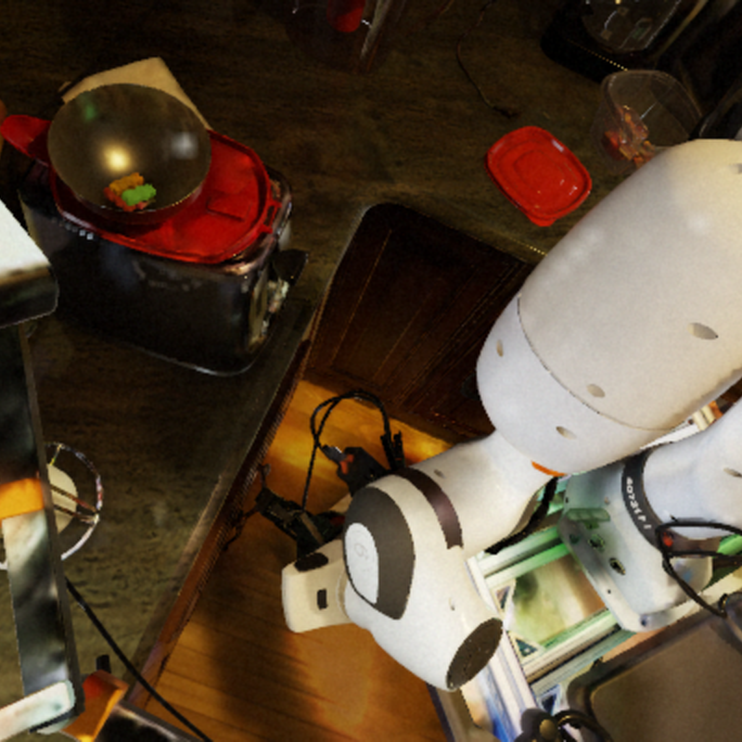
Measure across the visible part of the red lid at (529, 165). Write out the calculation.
Real span ≈ 15.9 cm
Endpoints: (501, 137), (574, 209)
Apparent span = √((574 − 501)² + (209 − 137)²) = 103 px
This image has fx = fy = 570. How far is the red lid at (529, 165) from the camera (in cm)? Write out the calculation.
Distance from the camera = focal length × real span / apparent span = 570 × 15.9 / 103 = 88.0 cm
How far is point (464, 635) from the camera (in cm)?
44.6
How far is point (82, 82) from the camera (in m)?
0.763
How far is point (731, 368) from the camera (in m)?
0.246
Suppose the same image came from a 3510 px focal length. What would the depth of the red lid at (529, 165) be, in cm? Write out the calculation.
Distance from the camera = focal length × real span / apparent span = 3510 × 15.9 / 103 = 541.8 cm
